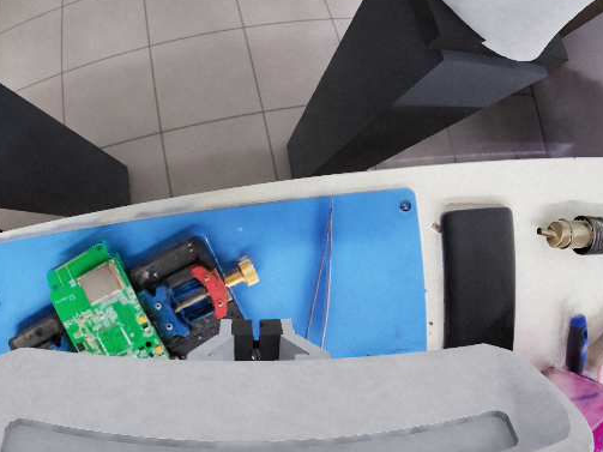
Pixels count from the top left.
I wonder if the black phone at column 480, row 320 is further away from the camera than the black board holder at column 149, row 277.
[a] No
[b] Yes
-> [b]
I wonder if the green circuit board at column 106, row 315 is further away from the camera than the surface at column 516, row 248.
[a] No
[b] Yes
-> [a]
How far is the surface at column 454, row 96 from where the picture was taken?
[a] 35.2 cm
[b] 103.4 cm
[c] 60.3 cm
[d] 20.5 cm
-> [a]
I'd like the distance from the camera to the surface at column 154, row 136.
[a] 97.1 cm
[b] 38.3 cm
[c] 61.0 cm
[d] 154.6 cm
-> [a]
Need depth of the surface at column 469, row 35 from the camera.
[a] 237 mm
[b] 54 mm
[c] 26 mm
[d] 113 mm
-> [a]
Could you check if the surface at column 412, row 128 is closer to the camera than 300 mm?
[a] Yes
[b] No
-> [b]
